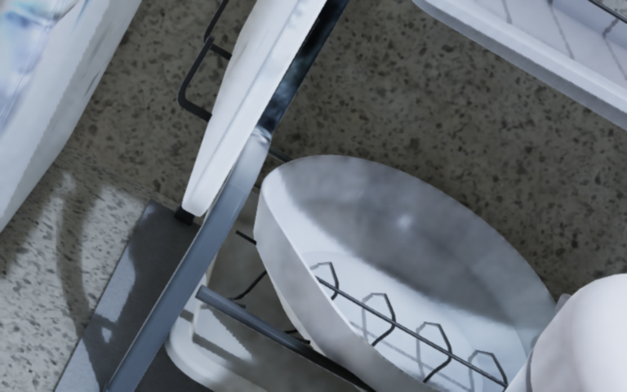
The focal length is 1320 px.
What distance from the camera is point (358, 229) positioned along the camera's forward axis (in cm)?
85.3

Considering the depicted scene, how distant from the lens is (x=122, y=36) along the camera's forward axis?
0.865 m

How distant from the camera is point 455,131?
0.900m

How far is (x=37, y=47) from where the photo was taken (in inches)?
19.10

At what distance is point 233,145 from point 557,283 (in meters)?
0.440

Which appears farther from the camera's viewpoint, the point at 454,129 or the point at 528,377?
the point at 454,129

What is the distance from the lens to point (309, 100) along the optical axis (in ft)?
2.953

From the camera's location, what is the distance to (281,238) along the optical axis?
2.279 feet

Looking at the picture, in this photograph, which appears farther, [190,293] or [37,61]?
[190,293]

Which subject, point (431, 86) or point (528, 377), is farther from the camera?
point (431, 86)

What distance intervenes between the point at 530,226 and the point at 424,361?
183 millimetres

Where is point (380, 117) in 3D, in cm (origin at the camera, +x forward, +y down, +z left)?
(90.0, -5.4, -4.6)

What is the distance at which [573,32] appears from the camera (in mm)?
768

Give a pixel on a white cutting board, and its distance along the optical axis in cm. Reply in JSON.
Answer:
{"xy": [260, 57], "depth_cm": 56.7}

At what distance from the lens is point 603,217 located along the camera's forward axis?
915 millimetres

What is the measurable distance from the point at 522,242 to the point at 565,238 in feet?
0.099

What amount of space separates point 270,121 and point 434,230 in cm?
20.4

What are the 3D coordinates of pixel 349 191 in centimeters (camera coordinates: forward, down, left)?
(85.1, -0.3, -2.3)
